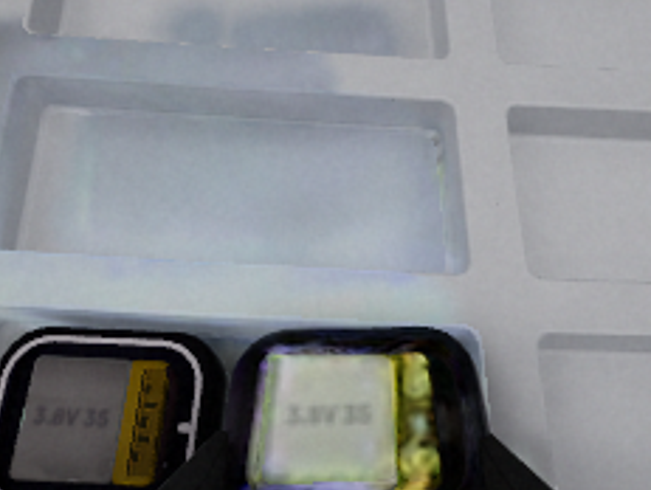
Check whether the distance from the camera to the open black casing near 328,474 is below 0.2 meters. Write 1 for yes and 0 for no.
1
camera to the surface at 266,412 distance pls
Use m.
0.101 meters.
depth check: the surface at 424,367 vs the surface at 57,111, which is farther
The surface at 57,111.
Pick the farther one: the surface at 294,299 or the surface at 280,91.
The surface at 280,91.
